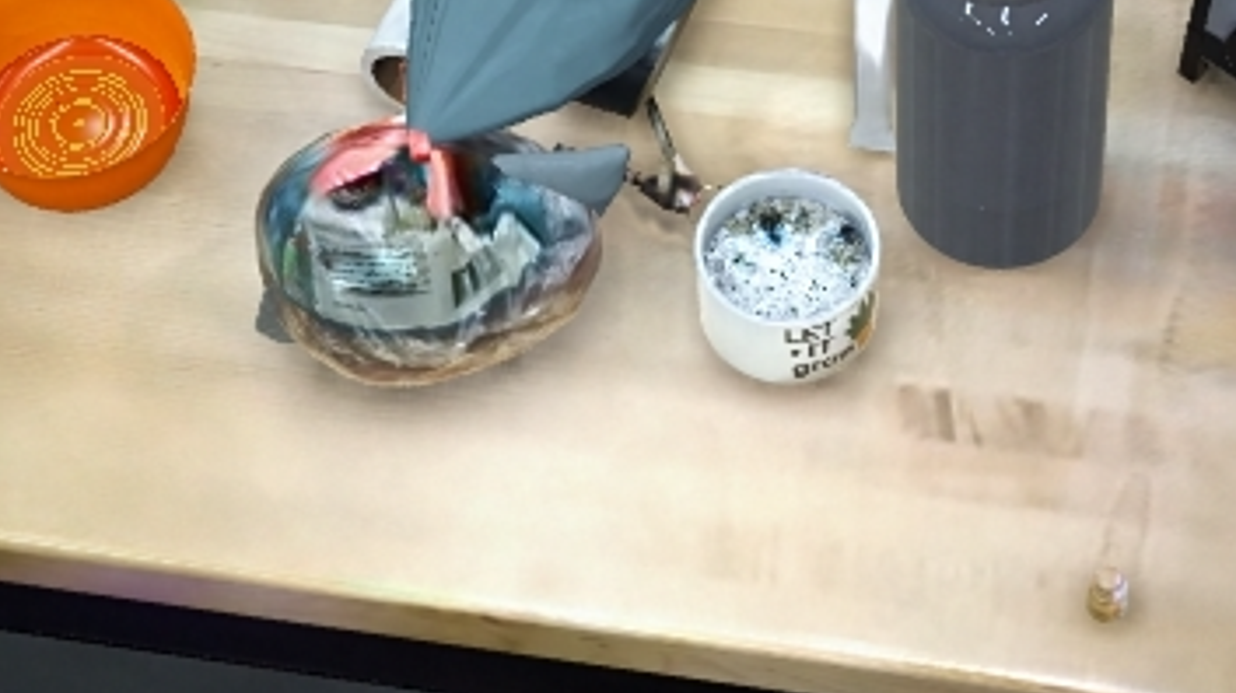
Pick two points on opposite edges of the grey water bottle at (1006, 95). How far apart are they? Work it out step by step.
Actual size: about 8.9 cm
Endpoints: (896, 89), (1105, 102)
Size in pixels = sqrt((1105 - 896)^2 + (102 - 89)^2) = 209 px
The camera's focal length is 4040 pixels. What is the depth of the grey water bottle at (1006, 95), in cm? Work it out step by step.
Depth = focal length * actual size / size in pixels = 4040 * 8.9 / 209 = 172.0 cm
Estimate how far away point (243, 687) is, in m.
2.765
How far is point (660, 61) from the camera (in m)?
1.860
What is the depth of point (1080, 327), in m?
1.771
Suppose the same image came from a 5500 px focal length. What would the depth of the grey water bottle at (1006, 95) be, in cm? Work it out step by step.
Depth = focal length * actual size / size in pixels = 5500 * 8.9 / 209 = 234.2 cm
